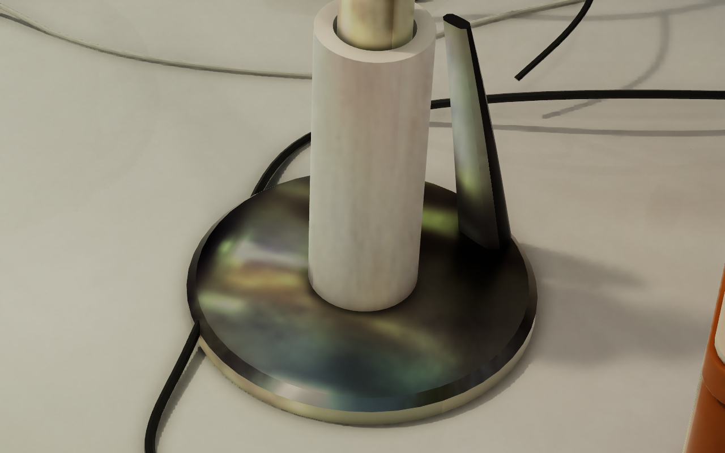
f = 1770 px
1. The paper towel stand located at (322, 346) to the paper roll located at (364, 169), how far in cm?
10.1 cm.
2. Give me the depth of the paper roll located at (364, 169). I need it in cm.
85.7 cm.
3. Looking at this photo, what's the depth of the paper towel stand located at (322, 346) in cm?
90.1 cm.
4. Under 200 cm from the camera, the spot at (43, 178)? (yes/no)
Yes.
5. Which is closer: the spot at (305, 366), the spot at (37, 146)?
The spot at (305, 366).
